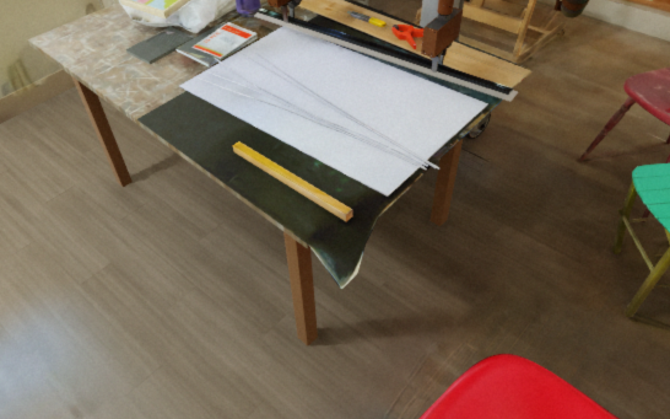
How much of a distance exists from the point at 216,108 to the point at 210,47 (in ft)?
1.136

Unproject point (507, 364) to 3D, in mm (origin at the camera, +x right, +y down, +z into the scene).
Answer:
(434, 390, 1363)

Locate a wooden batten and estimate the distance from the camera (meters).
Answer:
(290, 178), 1.408 meters

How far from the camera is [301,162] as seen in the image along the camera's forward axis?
4.891 ft

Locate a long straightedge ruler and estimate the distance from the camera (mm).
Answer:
(347, 43), 1856 mm

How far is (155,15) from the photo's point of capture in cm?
196.5

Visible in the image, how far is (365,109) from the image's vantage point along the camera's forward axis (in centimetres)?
165.1

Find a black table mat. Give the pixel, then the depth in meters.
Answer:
[206, 138], 1.578 meters

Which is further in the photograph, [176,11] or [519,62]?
[519,62]

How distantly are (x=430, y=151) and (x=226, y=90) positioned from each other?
0.693 meters

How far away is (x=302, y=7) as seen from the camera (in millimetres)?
2128

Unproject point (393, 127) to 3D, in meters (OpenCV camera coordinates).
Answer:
(0.168, -0.237, 1.588)

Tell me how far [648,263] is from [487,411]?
931 mm

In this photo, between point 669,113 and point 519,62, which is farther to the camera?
point 519,62

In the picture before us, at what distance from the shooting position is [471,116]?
1616 mm

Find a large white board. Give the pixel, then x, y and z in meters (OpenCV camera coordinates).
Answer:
(344,82), at (0.028, -0.404, 1.757)

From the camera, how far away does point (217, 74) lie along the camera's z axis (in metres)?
1.813

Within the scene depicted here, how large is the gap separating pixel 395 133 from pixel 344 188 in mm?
269

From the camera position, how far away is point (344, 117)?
64.07 inches

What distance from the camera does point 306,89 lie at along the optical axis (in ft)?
5.702

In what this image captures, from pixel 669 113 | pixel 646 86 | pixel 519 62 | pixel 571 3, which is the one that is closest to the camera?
pixel 571 3
